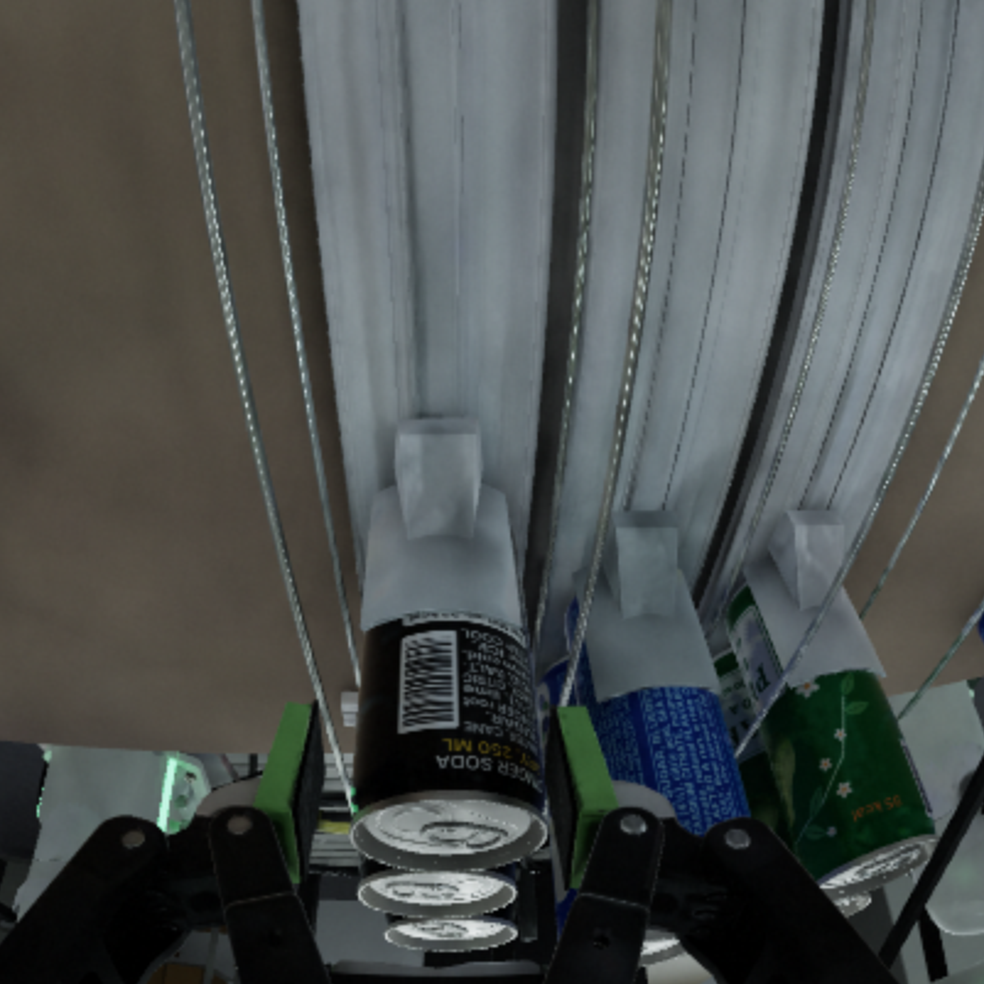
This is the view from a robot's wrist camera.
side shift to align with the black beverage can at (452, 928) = right: 1 centimeter
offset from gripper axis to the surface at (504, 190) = right: 2 centimeters; up: 13 centimeters
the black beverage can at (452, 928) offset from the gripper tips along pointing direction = 3 centimeters
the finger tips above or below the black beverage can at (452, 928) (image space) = above
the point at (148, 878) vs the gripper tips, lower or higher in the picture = lower
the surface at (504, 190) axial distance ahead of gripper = 6 centimeters
